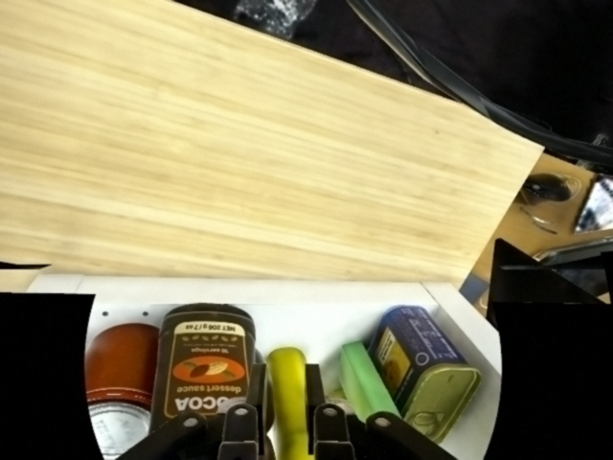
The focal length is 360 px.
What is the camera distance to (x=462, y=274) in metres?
0.412

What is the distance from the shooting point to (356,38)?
4.044ft

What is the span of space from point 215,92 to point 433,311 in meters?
0.291

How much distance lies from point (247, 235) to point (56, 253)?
165mm

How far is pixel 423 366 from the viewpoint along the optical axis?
0.971 feet

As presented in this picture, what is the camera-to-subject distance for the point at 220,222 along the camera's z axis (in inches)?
12.51

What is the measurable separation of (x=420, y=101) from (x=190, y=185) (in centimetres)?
20.5

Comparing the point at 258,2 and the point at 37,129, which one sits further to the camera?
the point at 258,2

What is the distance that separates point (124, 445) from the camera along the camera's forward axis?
26.0 centimetres

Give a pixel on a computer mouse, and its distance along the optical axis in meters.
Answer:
(562, 186), 0.721 meters

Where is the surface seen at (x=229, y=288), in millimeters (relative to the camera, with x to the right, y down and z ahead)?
(-72, 55, 332)

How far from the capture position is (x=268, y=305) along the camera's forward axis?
32.3 centimetres

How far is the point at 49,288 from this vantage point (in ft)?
0.937

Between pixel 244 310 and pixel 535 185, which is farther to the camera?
pixel 535 185

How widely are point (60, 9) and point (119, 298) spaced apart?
0.696ft

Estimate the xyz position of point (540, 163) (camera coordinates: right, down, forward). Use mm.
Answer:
(461, -132, 744)

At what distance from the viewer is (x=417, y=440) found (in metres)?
0.123

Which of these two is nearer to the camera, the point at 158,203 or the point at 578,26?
the point at 158,203
